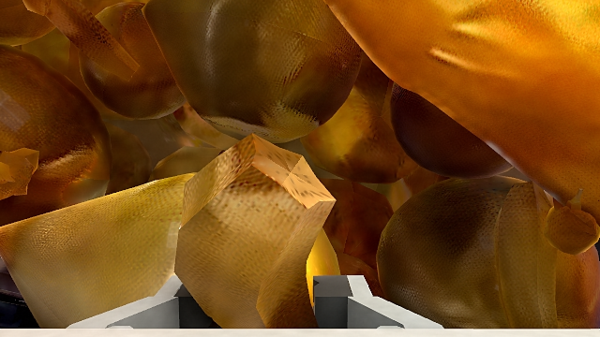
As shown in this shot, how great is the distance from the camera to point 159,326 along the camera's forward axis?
0.093 meters

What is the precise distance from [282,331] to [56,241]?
0.131m

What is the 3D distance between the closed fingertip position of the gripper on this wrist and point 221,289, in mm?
37

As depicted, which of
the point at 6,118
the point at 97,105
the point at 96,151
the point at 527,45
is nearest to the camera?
the point at 527,45

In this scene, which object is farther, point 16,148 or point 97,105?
point 97,105

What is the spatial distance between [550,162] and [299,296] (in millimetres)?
121

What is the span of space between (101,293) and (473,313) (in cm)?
16.0

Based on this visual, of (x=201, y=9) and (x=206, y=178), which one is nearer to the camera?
(x=206, y=178)

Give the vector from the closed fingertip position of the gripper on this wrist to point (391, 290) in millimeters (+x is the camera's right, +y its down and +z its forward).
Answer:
(61, 32, 109)

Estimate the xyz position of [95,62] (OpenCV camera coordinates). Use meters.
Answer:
(-0.115, -0.060, 0.223)

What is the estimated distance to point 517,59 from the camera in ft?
0.431

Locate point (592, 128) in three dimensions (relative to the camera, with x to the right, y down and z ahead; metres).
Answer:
(0.105, -0.014, 0.143)

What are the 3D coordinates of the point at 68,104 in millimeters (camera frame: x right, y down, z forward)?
(-135, -38, 233)

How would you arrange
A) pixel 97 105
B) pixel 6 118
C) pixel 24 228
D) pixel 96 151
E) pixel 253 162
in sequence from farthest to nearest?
pixel 97 105, pixel 96 151, pixel 6 118, pixel 24 228, pixel 253 162

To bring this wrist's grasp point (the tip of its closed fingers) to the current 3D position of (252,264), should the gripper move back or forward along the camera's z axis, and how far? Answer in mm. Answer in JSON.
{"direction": "back", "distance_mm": 43}

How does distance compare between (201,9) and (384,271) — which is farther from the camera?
(384,271)

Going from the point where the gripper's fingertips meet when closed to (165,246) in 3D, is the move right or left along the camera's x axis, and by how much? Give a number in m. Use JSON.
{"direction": "left", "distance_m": 0.036}

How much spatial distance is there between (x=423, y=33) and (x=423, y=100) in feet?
0.230

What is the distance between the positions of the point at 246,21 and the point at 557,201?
15.1 centimetres

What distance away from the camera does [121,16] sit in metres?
0.234

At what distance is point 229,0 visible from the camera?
0.173m

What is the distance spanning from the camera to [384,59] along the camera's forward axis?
0.147m

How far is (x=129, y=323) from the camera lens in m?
0.086

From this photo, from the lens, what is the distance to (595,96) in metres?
0.132

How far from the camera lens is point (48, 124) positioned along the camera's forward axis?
21.7cm

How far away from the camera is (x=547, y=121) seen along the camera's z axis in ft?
0.478

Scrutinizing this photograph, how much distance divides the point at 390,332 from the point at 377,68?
244 mm
